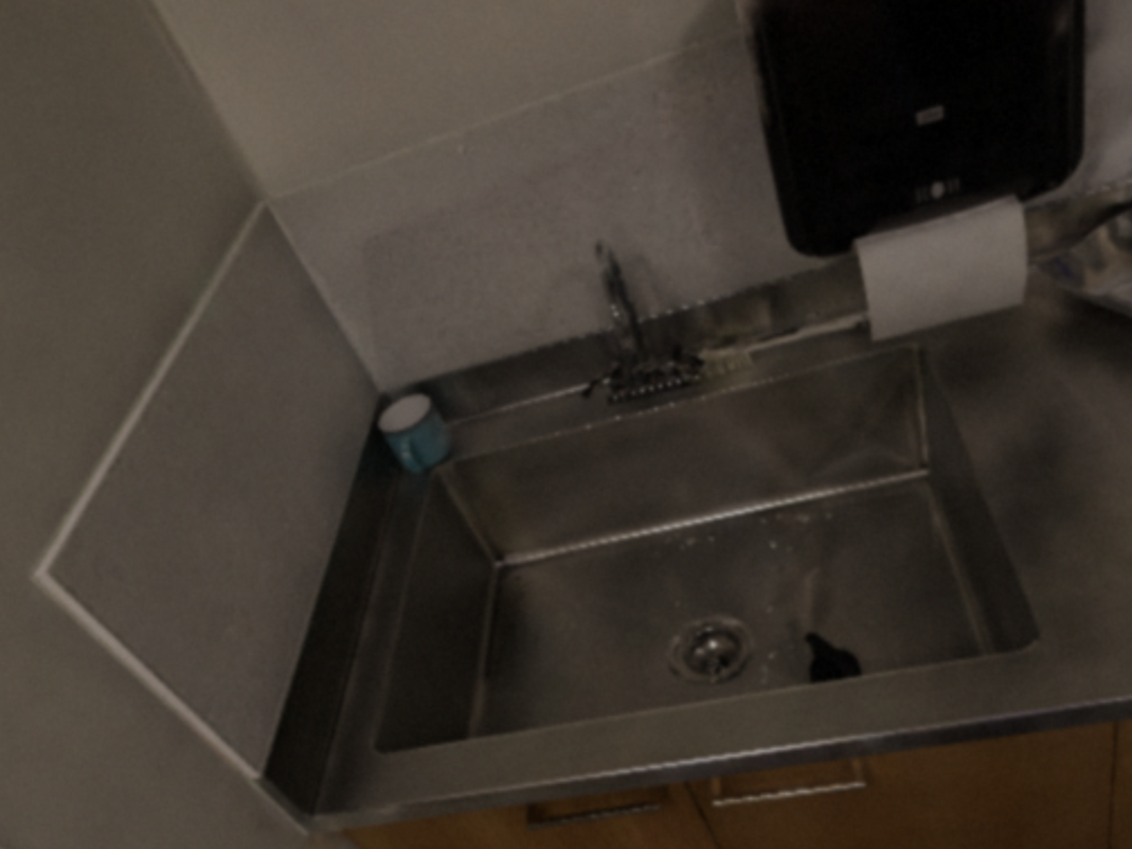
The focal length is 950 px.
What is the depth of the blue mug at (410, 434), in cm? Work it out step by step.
Physical span ≈ 9.4 cm
Edge pixels: (391, 447), (440, 416)
Apparent span = sqrt((440 - 391)^2 + (447 - 416)^2) = 58 px
Depth = focal length * physical span / apparent span = 950 * 9.4 / 58 = 154.0 cm
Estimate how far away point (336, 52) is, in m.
1.255
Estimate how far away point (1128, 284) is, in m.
1.297
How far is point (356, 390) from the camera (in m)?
1.546
